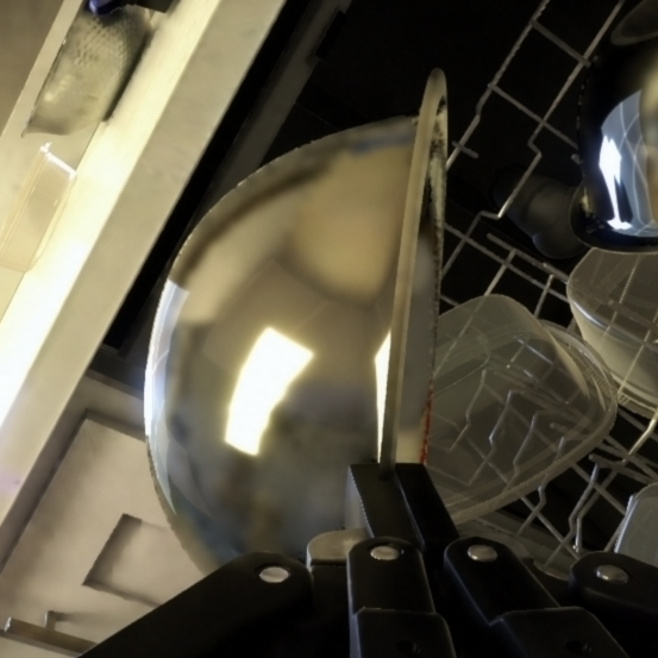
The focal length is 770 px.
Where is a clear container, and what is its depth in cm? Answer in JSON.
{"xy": [43, 183], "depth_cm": 97.2}
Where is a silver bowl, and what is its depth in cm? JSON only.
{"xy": [327, 300], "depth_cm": 17.6}
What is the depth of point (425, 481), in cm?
15.7
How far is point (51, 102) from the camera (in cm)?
86.9
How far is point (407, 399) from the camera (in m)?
0.341
